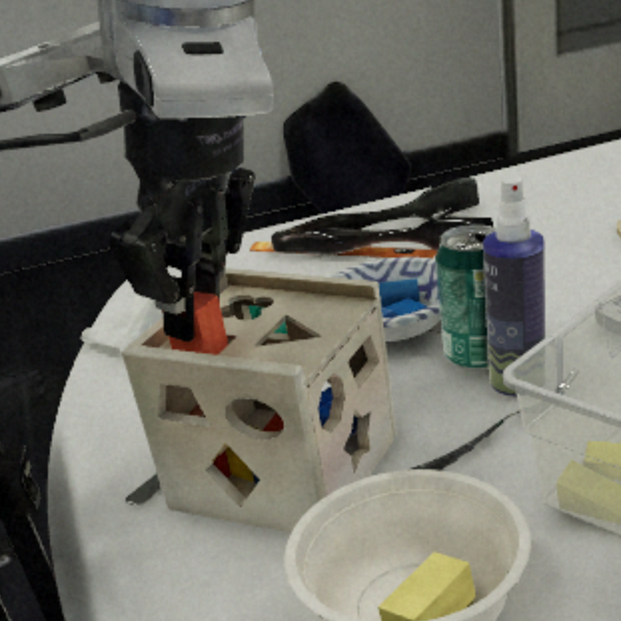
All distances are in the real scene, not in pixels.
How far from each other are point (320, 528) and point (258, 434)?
8.9 centimetres

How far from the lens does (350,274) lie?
40.30 inches

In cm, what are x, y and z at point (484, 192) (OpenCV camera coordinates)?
(22.9, -15.4, 128.0)

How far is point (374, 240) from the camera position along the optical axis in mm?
1136

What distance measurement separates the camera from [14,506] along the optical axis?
68.5 cm

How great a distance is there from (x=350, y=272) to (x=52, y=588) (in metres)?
0.449

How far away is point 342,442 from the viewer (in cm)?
70.9

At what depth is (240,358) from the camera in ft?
2.183

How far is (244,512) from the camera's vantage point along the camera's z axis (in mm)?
724

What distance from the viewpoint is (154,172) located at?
0.614 m

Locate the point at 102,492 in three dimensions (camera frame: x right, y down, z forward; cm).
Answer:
(-16.7, 14.8, 79.9)

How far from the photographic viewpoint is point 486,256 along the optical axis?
789mm
